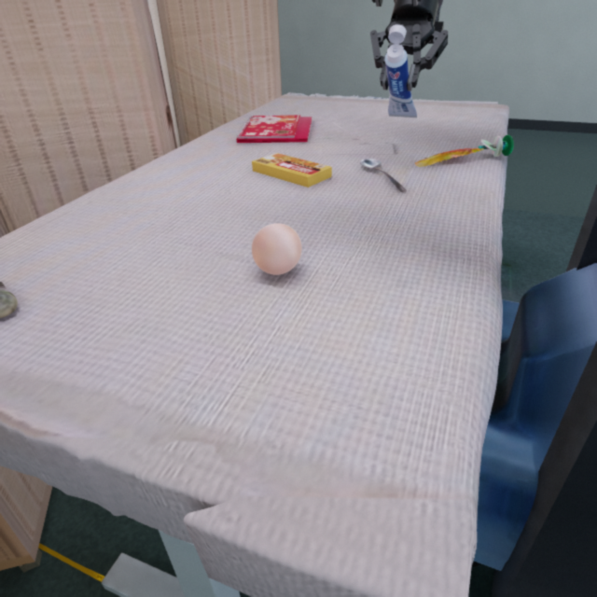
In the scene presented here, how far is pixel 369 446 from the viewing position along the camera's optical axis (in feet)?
1.180

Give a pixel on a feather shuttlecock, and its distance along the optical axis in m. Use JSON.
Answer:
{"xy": [497, 146], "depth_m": 0.913}

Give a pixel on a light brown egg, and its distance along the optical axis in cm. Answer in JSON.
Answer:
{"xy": [267, 244], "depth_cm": 53.4}

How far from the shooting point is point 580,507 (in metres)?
0.616

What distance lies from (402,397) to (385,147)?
0.746 metres

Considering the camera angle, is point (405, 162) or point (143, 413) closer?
point (143, 413)

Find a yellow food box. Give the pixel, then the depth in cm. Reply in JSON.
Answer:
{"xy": [307, 175], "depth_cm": 81.6}

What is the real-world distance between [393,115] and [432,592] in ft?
2.675

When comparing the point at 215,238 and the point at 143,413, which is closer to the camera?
the point at 143,413

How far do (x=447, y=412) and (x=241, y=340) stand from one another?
213 millimetres

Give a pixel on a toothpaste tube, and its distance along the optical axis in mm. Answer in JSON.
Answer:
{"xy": [397, 63], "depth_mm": 719}

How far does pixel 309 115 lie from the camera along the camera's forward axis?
1.282 m

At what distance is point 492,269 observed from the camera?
1.903ft

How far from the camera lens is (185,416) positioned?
39.1 cm

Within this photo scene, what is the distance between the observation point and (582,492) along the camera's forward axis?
1.971 ft

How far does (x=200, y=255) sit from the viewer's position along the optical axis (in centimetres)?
62.8

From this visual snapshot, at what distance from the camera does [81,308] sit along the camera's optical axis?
53.2 centimetres

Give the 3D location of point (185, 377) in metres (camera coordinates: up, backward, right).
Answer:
(-0.075, -0.431, -0.108)

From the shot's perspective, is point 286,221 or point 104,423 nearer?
point 104,423

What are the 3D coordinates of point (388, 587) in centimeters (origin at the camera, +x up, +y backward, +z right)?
(-17.6, -27.6, 5.5)

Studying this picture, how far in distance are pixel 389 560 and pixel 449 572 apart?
0.120ft
